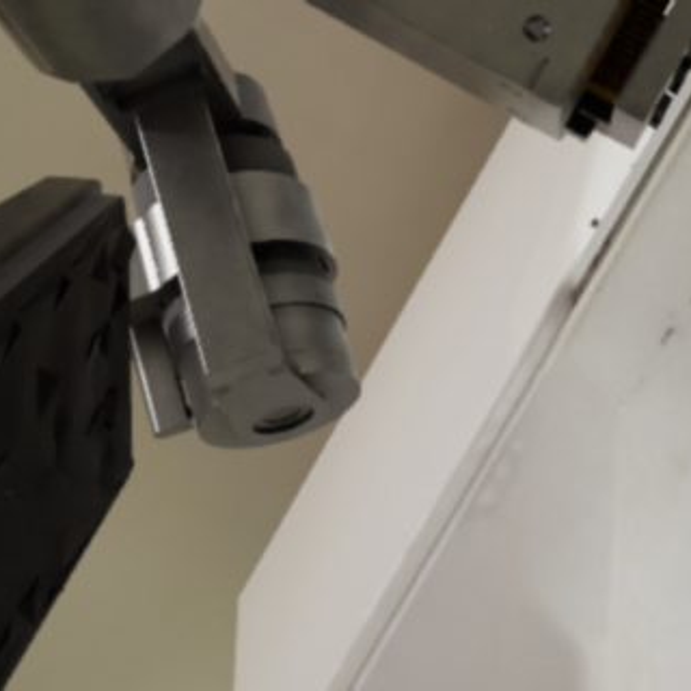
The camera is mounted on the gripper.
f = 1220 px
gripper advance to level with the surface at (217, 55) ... 396 mm
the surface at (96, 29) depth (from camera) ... 389 mm
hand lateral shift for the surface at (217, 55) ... 96 mm to the left
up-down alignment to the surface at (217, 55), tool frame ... 26 mm down
